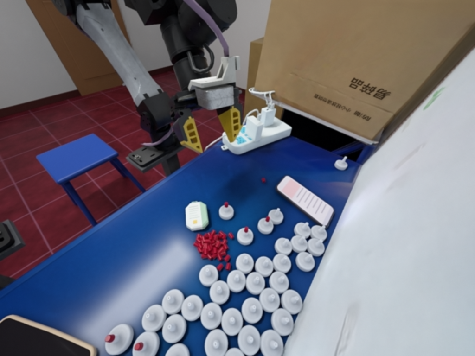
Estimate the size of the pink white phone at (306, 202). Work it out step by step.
Real size ~ 14.4 cm
Endpoints: (279, 182), (330, 220)
Apparent size = sqrt((330 - 279)**2 + (220 - 182)**2) = 64 px
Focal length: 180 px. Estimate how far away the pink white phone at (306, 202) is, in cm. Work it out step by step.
Depth = focal length * real size / apparent size = 180 * 14.4 / 64 = 40.5 cm
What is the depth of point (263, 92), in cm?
59.8
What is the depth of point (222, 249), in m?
0.336
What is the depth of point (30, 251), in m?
1.059
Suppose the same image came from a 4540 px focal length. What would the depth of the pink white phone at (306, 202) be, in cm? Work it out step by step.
Depth = focal length * real size / apparent size = 4540 * 14.4 / 64 = 1021.5 cm
